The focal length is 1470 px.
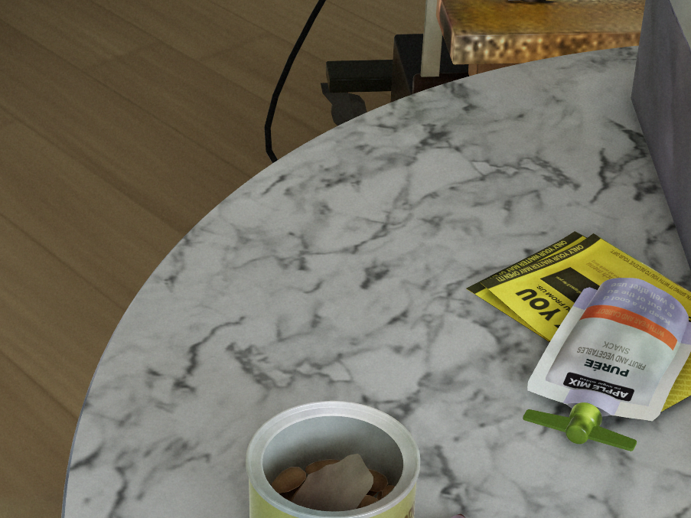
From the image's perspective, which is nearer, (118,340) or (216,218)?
(118,340)

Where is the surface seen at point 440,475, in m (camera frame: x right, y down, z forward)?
(0.052, 0.118, 0.800)

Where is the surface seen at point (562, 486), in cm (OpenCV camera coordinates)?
(11.8, 12.3, 79.5)

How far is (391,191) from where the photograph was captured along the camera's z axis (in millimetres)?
1040

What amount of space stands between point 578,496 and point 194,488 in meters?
0.21

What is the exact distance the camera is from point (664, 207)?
1.03 metres

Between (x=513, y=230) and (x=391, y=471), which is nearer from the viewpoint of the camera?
(x=391, y=471)

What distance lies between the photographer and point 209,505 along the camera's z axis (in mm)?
777

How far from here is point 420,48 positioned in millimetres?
2255

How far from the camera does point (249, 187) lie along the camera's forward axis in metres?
1.04

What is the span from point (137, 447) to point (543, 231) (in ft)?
1.10

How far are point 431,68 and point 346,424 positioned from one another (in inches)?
28.72

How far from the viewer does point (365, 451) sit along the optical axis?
0.77 metres

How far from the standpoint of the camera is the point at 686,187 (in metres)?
0.98

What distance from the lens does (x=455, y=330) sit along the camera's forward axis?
2.976 feet

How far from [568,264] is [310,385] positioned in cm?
20.8

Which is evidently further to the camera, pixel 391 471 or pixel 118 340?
pixel 118 340

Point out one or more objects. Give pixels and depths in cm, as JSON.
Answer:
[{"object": "puree packet", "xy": [604, 339], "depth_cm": 86.8}]
